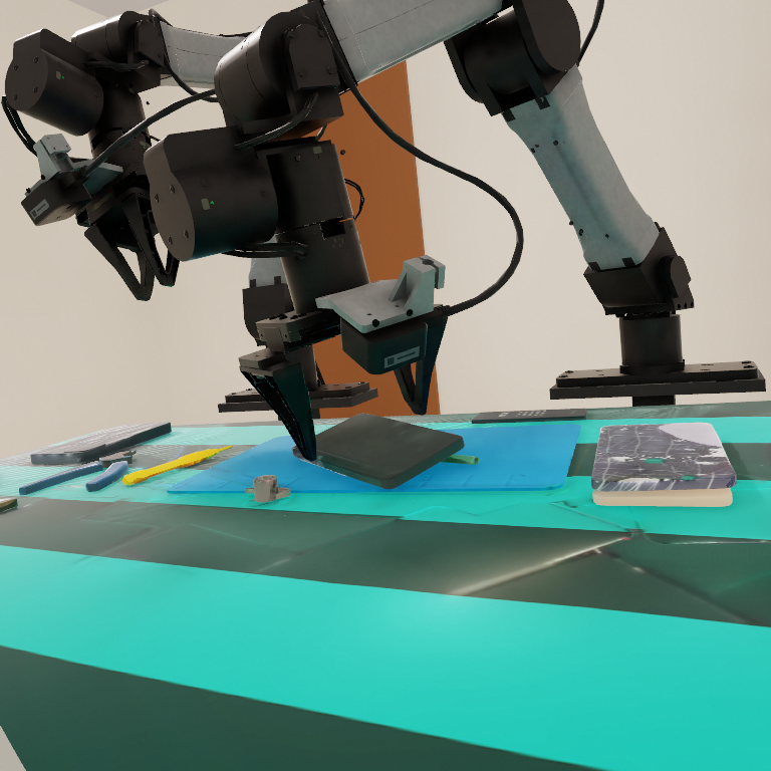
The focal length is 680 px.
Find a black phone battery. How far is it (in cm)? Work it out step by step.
Location: (497, 415)
Endpoints: (473, 418), (587, 414)
Size in the image = sqrt((587 - 473)^2 + (418 - 414)^2) = 114 px
Real size ≈ 10.5 cm
Depth = focal length * real size / size in the image = 680 * 10.5 / 114 = 62.6 cm
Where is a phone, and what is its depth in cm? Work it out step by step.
Location: (141, 434)
Endpoints: (36, 464), (169, 422)
Size in the image = sqrt((169 - 36)^2 + (464 - 422)^2) = 139 px
Real size ≈ 15.4 cm
Depth = focal length * real size / size in the image = 680 * 15.4 / 139 = 75.3 cm
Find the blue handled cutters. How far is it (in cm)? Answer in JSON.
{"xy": [113, 470], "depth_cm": 57.6}
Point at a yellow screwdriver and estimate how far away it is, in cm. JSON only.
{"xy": [138, 474], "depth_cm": 54.7}
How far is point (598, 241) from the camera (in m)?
0.672
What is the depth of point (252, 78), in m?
0.421
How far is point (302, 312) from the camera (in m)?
0.467
